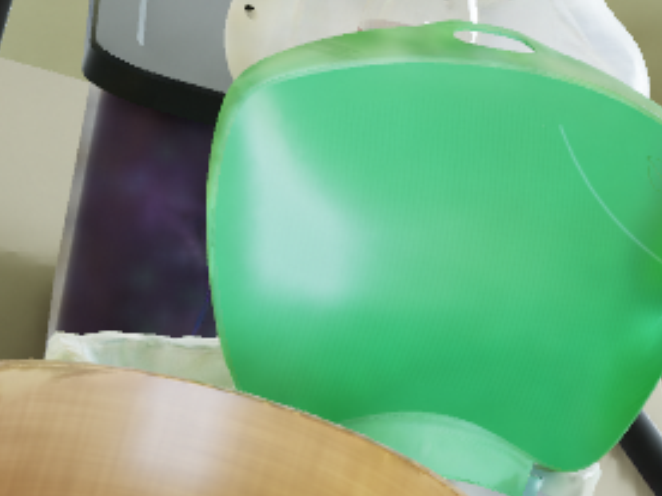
Who's closer to the camera, pixel 562,305 or pixel 39,248? Pixel 562,305.
Which is the more distant of pixel 622,99 and pixel 209,80? Pixel 209,80.
Please report the distance between the lens and pixel 161,422. Round it. 2.8 m.
camera to pixel 562,490 distance pls
Round it. 3.0 m.
Estimate the camera's range to pixel 291,118. Round it. 2.9 m.
